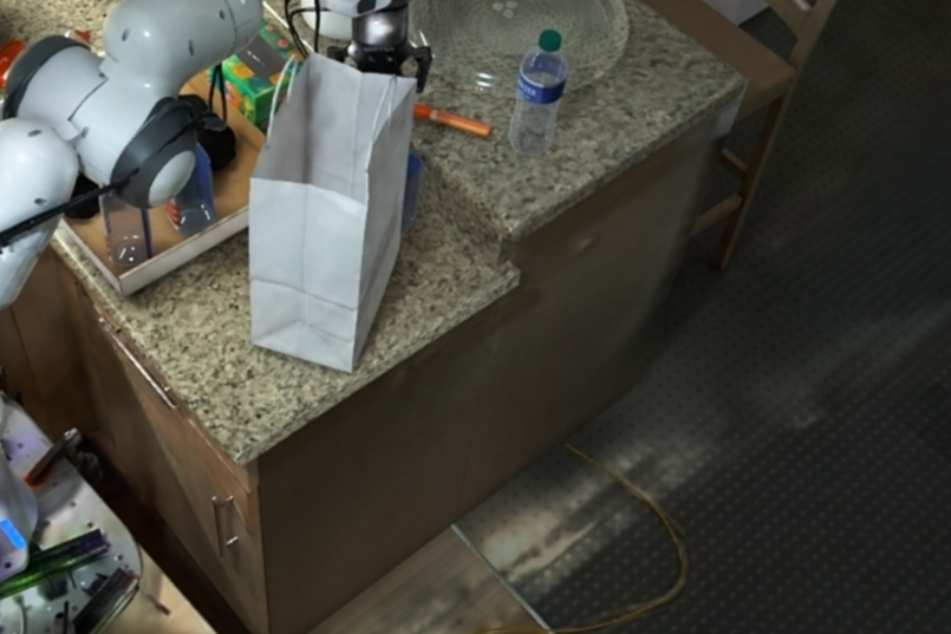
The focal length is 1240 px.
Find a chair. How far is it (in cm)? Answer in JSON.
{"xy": [769, 80], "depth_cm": 234.8}
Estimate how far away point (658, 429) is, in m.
2.643
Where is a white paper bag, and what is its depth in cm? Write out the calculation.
Location: (353, 175)
Edges: (287, 354), (362, 73)
Apparent size = sqrt((362 - 287)^2 + (354 - 73)^2) = 291 px
Real size: about 39.2 cm
Depth = focal length * real size / apparent size = 1240 * 39.2 / 291 = 167.0 cm
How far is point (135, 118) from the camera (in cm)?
123.7
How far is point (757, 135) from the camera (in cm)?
319.2
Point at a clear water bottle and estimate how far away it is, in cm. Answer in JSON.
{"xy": [539, 79], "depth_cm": 166.3}
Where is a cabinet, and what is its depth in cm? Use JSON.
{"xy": [226, 511], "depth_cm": 191.2}
